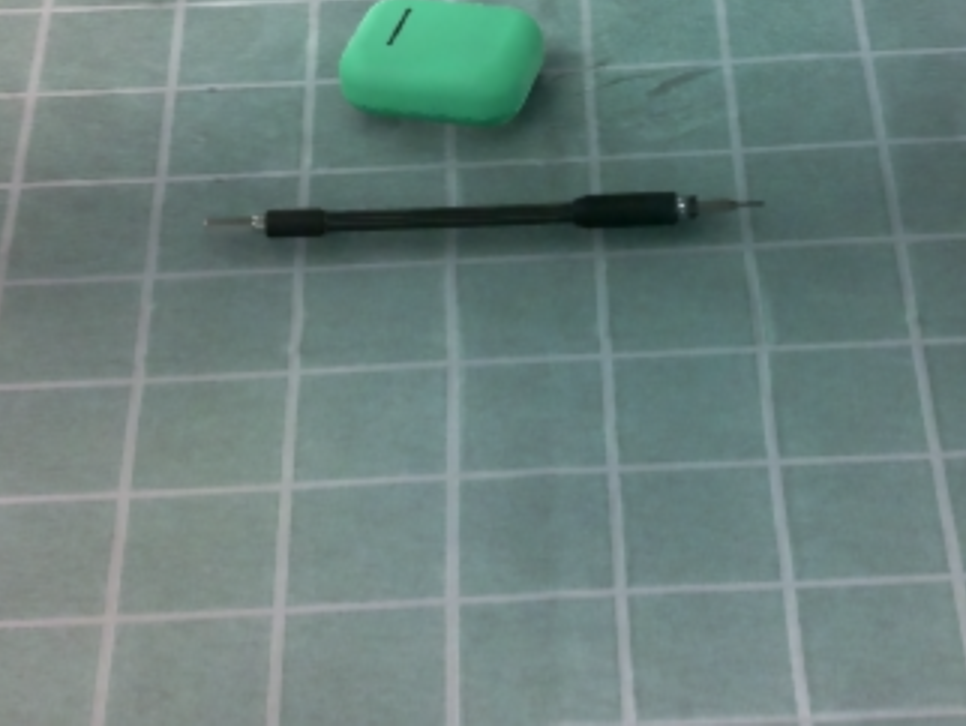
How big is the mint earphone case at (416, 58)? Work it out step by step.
Actual span ~ 5.2 cm
Edges: (345, 50), (536, 72)
Span in pixels = sqrt((536 - 345)**2 + (72 - 50)**2) = 192 px
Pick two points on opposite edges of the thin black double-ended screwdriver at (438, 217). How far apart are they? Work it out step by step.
Actual span ~ 14.6 cm
Edges: (204, 228), (764, 204)
Span in pixels = sqrt((764 - 204)**2 + (228 - 204)**2) = 561 px
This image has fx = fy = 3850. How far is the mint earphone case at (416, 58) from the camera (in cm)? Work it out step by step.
Distance = focal length * actual span / span in pixels = 3850 * 5.2 / 192 = 104.3 cm
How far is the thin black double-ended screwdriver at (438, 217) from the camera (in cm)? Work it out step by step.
Distance = focal length * actual span / span in pixels = 3850 * 14.6 / 561 = 100.2 cm
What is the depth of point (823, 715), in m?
0.845
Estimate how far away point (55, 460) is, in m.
0.931
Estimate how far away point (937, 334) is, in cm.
96.5
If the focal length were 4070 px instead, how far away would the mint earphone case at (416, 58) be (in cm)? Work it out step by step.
Distance = focal length * actual span / span in pixels = 4070 * 5.2 / 192 = 110.2 cm
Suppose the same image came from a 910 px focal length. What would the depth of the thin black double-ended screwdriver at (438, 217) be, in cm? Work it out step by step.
Distance = focal length * actual span / span in pixels = 910 * 14.6 / 561 = 23.7 cm
